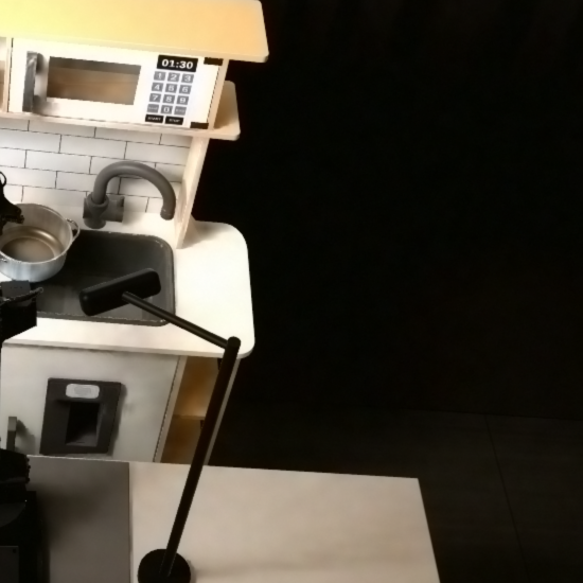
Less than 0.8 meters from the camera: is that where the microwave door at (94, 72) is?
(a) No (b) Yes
(a) No
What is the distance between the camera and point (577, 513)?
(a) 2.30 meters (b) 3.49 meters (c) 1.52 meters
(a) 2.30 meters
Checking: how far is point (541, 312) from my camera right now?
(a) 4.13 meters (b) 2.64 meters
(b) 2.64 meters
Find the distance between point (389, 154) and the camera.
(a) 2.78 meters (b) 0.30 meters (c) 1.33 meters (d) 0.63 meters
(a) 2.78 meters
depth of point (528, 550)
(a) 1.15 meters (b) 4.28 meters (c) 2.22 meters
(c) 2.22 meters
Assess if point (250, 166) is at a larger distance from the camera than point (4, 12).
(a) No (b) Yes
(b) Yes
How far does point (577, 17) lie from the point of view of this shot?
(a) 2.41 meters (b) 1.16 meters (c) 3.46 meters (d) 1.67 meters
(a) 2.41 meters
